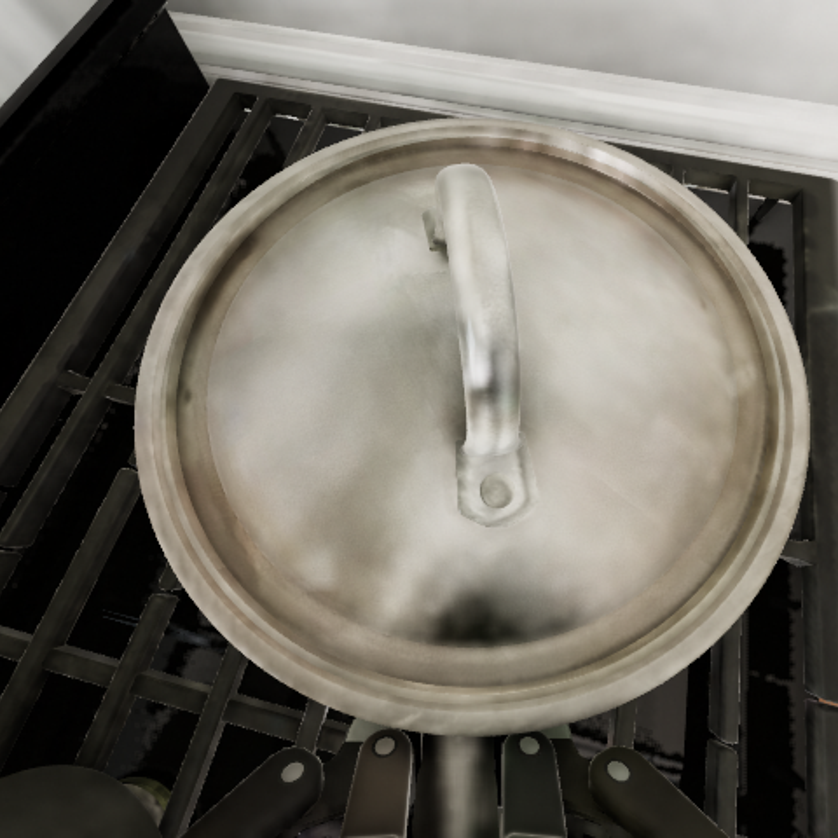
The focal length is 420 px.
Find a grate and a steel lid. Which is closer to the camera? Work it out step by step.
Grate: pixel (21, 421), depth ≈ 26.2 cm
Steel lid: pixel (517, 503), depth ≈ 10.4 cm
Comparison: 10.4 < 26.2
Answer: steel lid
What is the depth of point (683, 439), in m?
0.12
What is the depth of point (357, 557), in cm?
10.6
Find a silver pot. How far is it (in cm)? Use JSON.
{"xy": [706, 596], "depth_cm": 10.4}
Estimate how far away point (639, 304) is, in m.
0.13
